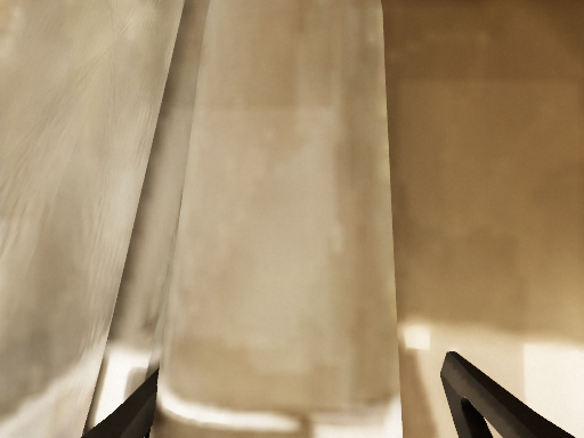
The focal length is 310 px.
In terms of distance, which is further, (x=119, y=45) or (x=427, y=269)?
(x=427, y=269)

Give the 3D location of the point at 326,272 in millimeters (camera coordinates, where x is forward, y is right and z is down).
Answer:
(91, 10, 15)

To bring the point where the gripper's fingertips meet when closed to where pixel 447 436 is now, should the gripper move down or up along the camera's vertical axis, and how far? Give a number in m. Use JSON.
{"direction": "down", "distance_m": 0.037}

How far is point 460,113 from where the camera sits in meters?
0.162

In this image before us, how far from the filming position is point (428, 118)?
16.5 cm

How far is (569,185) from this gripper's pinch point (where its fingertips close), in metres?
0.141

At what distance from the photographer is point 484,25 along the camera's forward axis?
170 millimetres

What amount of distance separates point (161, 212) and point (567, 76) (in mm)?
202

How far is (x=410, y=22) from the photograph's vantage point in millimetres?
180

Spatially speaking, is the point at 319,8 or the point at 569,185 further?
the point at 569,185

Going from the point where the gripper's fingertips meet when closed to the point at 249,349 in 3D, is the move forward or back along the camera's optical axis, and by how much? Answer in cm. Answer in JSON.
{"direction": "back", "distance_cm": 3.3}

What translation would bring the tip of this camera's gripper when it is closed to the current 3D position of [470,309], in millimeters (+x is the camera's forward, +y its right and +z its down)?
(20, 72, -14)

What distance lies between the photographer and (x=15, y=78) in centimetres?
7.2

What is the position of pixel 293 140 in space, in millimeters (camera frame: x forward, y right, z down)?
(100, 1, -25)

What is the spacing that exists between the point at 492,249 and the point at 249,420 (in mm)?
127

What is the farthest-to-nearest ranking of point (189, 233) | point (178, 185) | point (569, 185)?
point (569, 185) → point (178, 185) → point (189, 233)

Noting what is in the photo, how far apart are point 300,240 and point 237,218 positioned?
0.021 m

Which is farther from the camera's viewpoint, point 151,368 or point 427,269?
point 427,269

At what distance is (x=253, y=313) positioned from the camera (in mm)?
89

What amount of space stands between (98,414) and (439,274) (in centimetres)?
14.7

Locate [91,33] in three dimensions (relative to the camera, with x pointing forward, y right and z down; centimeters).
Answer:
(9.1, -5.9, -5.4)

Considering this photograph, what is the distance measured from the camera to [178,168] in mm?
122

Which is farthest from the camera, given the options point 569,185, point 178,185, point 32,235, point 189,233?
point 569,185

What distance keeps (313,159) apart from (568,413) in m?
0.145

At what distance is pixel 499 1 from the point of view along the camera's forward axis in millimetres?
171

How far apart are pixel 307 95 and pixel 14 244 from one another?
9.0cm

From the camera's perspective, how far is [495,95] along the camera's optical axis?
160 mm
